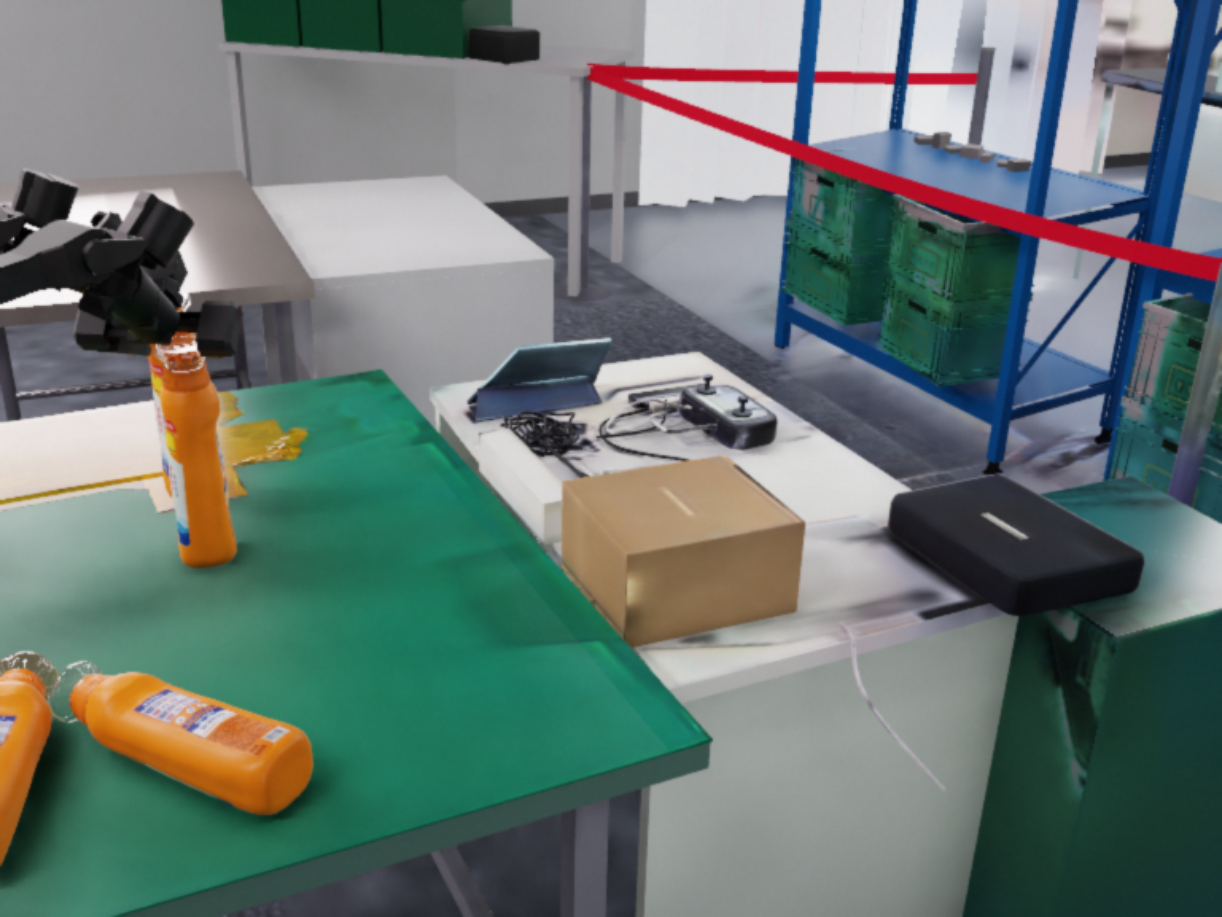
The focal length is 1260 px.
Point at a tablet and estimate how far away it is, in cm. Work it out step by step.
Pixel: (541, 368)
Endpoints: (479, 387), (599, 369)
Size in pixels = sqrt((599 - 479)^2 + (387 - 369)^2) = 121 px
True size: about 21.6 cm
Depth = focal length * true size / size in pixels = 1260 * 21.6 / 121 = 224.9 cm
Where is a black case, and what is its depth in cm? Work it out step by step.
Pixel: (1019, 540)
Endpoints: (910, 490), (1102, 598)
Size in pixels = sqrt((1102 - 910)^2 + (598 - 490)^2) = 220 px
True size: about 29.5 cm
Depth = focal length * true size / size in pixels = 1260 * 29.5 / 220 = 169.0 cm
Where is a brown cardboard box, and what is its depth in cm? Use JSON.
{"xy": [659, 581], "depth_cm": 148.1}
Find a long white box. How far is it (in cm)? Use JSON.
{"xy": [541, 515], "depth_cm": 171.8}
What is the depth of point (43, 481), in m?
1.83
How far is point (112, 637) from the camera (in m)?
1.47
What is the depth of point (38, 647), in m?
1.45
